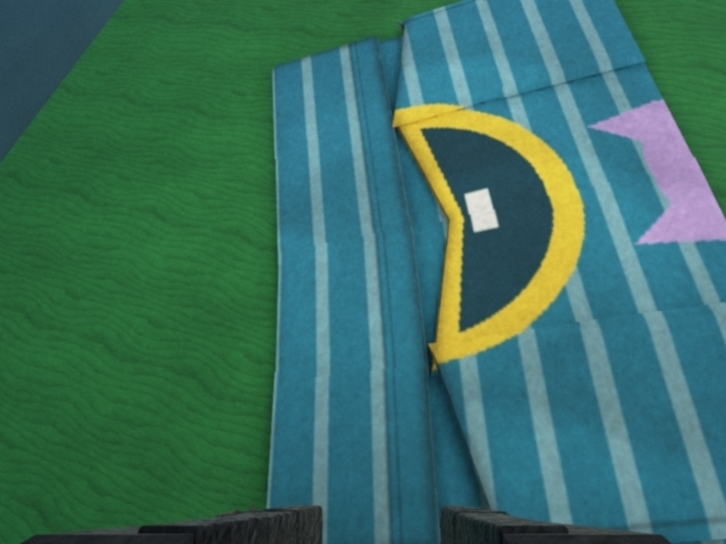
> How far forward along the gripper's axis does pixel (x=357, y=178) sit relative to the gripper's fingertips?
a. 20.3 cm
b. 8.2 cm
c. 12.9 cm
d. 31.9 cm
c. 12.9 cm
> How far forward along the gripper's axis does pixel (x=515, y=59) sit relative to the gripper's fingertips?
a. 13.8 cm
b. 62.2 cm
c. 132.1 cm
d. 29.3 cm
a. 13.8 cm
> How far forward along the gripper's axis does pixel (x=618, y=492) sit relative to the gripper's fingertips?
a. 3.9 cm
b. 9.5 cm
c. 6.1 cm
a. 3.9 cm
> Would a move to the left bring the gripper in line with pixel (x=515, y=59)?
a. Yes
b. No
b. No
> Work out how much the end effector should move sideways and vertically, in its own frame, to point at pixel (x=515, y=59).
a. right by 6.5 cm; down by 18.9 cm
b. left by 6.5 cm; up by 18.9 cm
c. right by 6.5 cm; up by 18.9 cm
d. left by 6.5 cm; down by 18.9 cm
c. right by 6.5 cm; up by 18.9 cm
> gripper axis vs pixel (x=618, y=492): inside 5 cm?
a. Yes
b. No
b. No
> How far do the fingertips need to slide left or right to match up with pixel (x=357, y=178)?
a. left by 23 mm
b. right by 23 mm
a. left by 23 mm
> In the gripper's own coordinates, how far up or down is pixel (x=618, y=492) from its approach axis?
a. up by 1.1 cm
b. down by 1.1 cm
b. down by 1.1 cm
